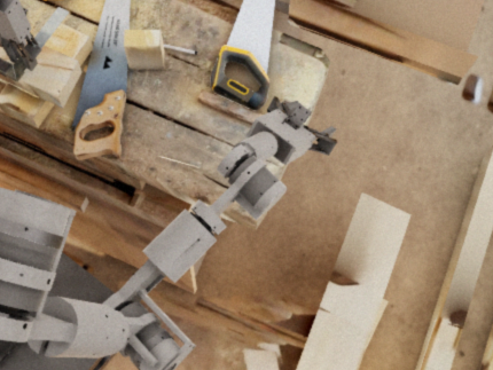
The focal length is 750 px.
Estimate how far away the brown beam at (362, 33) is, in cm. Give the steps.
Physical size ≈ 45.8 cm
Edges: (289, 7), (468, 71)
Size in the image = √((468 - 289)² + (71 - 7)²) = 190 px
Depth = focal length × physical size / size in the image = 750 × 45.8 / 190 = 180.8 cm
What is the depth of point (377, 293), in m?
2.23
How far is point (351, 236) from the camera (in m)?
2.29
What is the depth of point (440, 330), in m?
2.38
